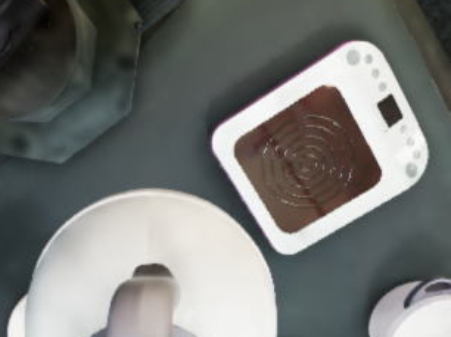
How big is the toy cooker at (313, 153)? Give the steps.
Physical span ≈ 18.3 cm
Opposite edges: (241, 198), (405, 97)
Span in the image = √((405 - 241)² + (198 - 97)²) = 193 px
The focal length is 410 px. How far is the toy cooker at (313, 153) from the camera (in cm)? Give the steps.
Depth = focal length · physical span / span in the image = 410 · 18.3 / 193 = 38.9 cm
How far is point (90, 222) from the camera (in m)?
0.17
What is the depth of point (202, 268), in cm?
15.6
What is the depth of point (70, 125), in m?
0.39
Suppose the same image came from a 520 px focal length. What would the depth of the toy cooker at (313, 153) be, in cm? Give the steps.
Depth = focal length · physical span / span in the image = 520 · 18.3 / 193 = 49.3 cm
